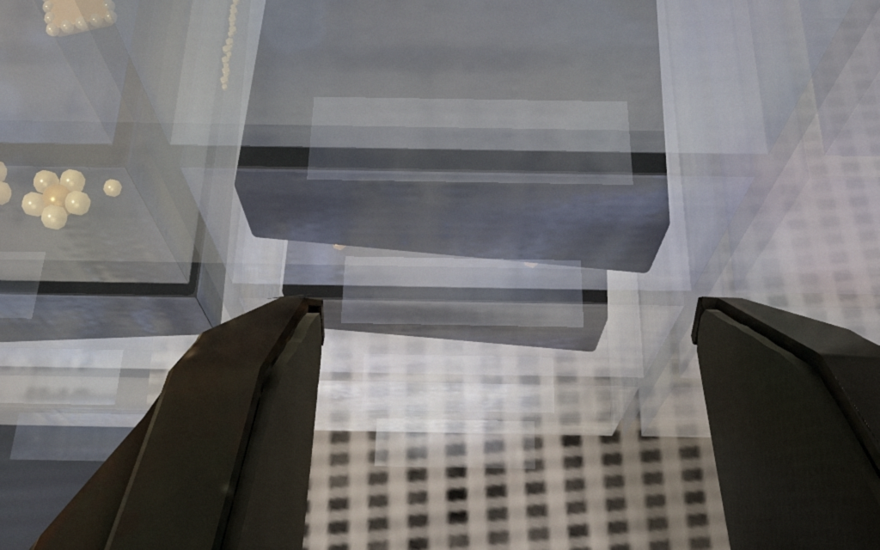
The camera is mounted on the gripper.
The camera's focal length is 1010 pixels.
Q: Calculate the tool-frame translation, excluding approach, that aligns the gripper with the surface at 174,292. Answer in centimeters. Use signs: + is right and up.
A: [-4.5, -1.2]
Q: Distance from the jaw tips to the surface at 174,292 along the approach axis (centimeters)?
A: 2.2
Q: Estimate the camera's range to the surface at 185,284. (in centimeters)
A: 13.6
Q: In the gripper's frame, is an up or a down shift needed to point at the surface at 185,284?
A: down
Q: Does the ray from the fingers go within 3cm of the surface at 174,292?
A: No.
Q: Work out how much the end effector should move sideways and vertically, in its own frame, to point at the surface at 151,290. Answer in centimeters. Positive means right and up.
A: [-4.8, -1.1]
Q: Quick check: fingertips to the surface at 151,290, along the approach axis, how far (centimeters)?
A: 2.3
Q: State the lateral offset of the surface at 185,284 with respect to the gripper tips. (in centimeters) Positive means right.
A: -4.4
